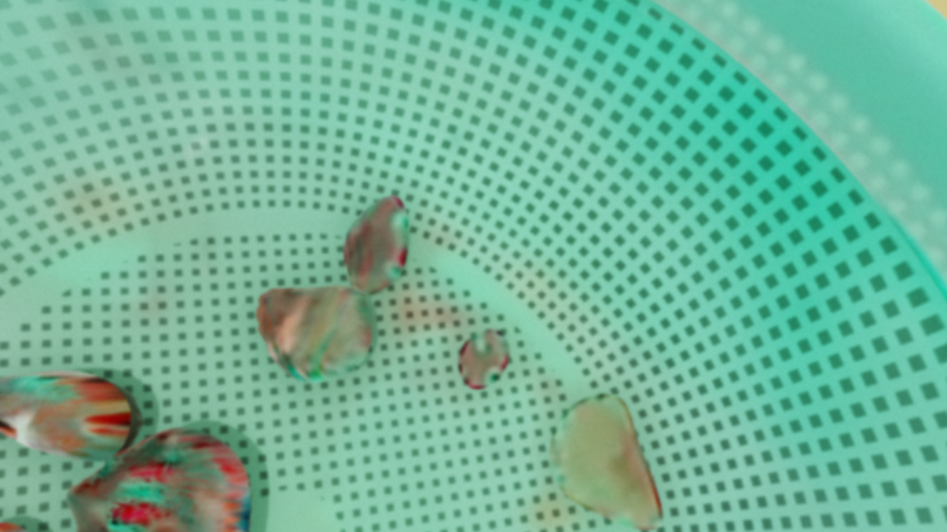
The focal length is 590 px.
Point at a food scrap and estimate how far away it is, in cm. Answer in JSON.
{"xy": [65, 397], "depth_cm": 12.7}
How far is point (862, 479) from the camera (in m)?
0.129
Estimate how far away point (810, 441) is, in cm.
13.8
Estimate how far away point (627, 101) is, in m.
0.146
